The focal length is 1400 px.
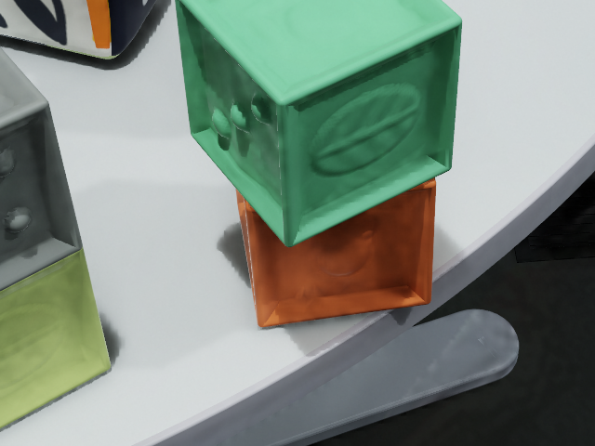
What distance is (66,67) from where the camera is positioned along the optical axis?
1.674ft

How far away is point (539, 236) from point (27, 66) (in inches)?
39.79

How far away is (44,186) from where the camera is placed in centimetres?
35.6

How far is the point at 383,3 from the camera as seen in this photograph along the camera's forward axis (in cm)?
36.2

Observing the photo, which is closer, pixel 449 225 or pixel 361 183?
pixel 361 183

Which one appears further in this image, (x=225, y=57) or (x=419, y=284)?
(x=419, y=284)

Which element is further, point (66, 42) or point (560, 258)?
point (560, 258)

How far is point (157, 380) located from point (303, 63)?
0.12 metres

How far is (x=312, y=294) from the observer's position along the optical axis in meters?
0.42

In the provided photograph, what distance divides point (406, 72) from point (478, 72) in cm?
14.7

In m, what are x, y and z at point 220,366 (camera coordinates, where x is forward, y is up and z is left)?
(0.415, -0.042, 0.023)

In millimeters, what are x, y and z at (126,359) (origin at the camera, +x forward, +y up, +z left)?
(418, -40, 51)

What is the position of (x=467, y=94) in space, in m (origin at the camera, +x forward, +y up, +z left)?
(0.492, 0.045, -0.060)

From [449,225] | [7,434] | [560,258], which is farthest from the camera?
[560,258]

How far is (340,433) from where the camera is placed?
1.28 metres

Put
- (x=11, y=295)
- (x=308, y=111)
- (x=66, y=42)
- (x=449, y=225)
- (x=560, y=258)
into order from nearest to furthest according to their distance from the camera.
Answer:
(x=308, y=111) < (x=11, y=295) < (x=449, y=225) < (x=66, y=42) < (x=560, y=258)

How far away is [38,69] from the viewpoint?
0.51 metres

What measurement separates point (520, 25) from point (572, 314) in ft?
2.96

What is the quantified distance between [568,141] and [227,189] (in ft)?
0.38

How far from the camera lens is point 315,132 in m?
0.35

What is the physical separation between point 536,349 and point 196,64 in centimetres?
102.2

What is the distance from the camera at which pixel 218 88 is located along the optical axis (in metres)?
0.38

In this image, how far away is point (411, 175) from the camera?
38.4 centimetres
